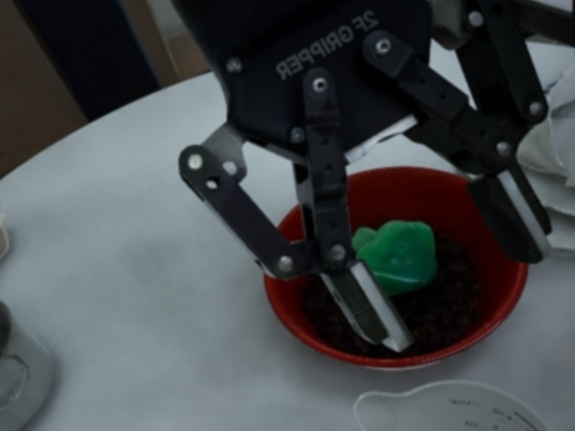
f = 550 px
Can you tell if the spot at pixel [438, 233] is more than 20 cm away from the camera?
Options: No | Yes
Yes
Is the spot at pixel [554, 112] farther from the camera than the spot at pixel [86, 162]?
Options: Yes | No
No
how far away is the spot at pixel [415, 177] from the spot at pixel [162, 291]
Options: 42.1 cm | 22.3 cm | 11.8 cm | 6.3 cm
22.3 cm
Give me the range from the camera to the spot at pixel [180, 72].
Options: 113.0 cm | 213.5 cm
113.0 cm
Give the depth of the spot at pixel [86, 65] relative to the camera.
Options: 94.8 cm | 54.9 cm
94.8 cm
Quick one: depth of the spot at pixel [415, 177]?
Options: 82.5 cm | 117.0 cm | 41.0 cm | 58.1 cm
41.0 cm
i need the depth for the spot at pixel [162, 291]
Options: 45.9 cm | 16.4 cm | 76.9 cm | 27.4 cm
45.9 cm
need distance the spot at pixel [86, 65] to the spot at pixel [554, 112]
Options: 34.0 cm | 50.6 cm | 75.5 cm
75.5 cm
